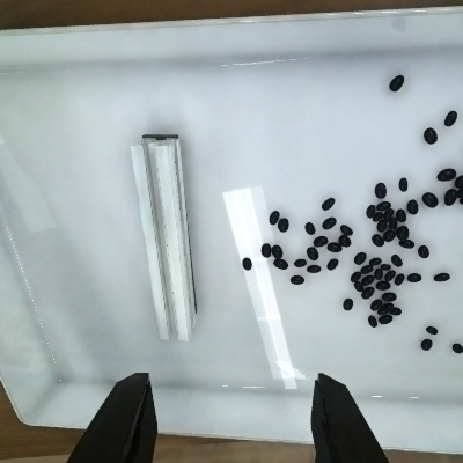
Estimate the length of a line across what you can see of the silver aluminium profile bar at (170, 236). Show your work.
Real span ≈ 2.6 cm
Edge pixels: (143, 240), (188, 235)
Apparent span = √((188 - 143)² + (240 - 235)²) = 45 px
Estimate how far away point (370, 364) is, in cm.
25.0
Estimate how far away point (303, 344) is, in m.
0.248
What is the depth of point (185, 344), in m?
0.258
